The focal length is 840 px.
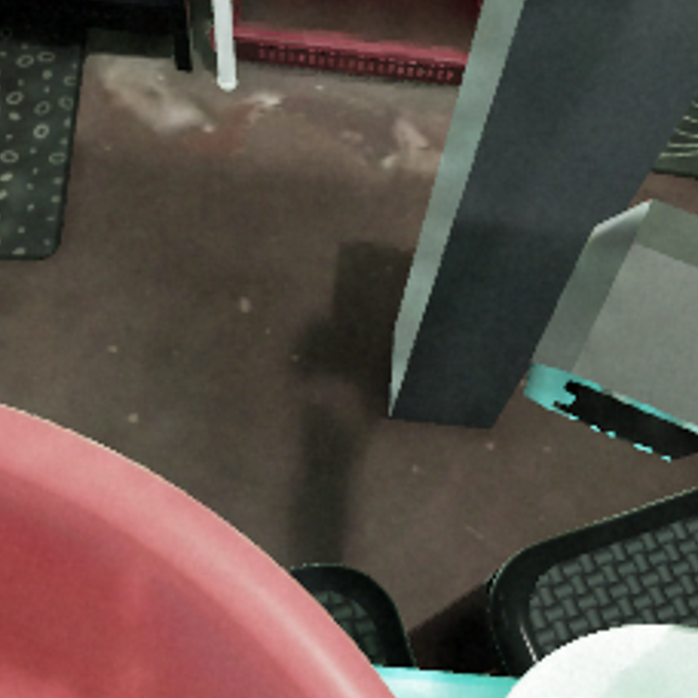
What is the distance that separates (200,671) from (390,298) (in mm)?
1021

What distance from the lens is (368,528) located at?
106.9 cm

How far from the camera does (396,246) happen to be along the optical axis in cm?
128.5

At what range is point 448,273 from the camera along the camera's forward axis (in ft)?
2.773

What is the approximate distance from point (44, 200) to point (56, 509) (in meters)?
1.135

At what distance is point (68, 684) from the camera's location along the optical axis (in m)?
0.313

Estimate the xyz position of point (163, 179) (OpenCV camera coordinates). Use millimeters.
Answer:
(-276, -242, 1306)

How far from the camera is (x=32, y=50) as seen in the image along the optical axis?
1.396m

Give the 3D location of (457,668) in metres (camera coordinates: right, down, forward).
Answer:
(0.102, 0.301, 0.754)

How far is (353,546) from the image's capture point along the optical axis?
41.56 inches

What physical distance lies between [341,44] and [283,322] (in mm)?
444

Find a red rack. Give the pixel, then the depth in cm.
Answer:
(298, 22), 146.5 cm

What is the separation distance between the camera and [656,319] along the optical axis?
0.363 feet

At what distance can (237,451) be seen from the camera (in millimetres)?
1105
